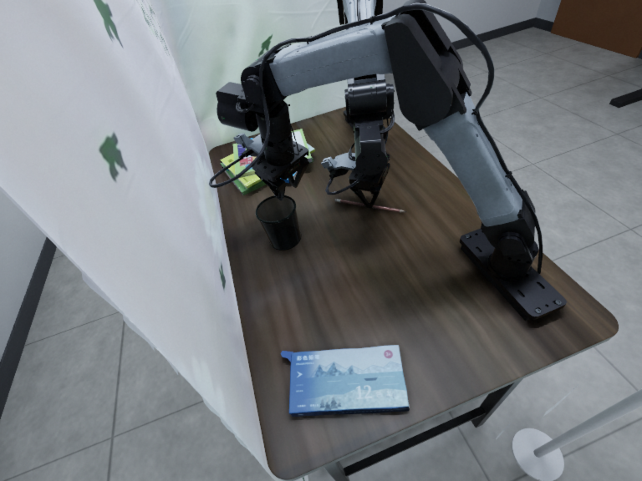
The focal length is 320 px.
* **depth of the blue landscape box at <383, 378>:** 508 mm
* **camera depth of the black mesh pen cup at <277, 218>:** 771 mm
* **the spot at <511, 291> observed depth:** 562 mm
